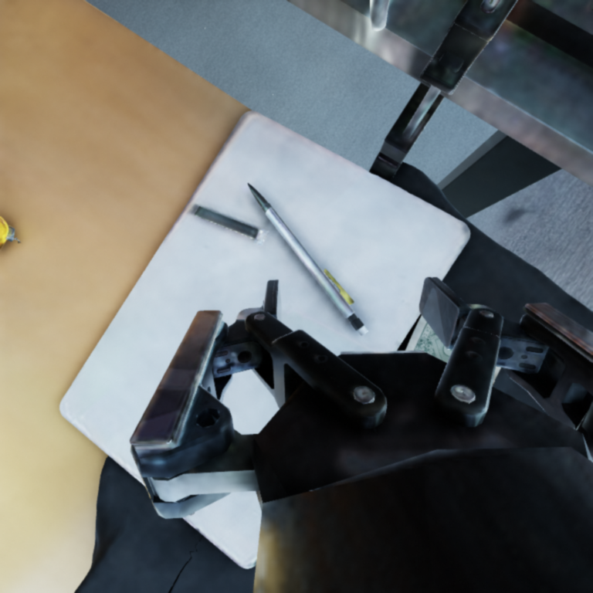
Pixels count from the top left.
Input: Is the distance from the camera to the spot at (537,292) smaller than the distance from the camera to the spot at (191,330)? Reply YES or NO.
Output: NO
Input: Guess how far the spot at (280,285) is from the lens.
Output: 22.6 cm
Input: So how far away from us is the spot at (107,45) in this picture?
Output: 25.6 cm
Input: Tell me the distance from the viewpoint to the spot at (1,557).
Output: 24.5 cm
Input: Where along the depth axis is the spot at (408,366), counting from the camera?
Output: 9.4 cm
Input: Compute the depth of the spot at (299,520) in camera coordinates.
Output: 4.8 cm
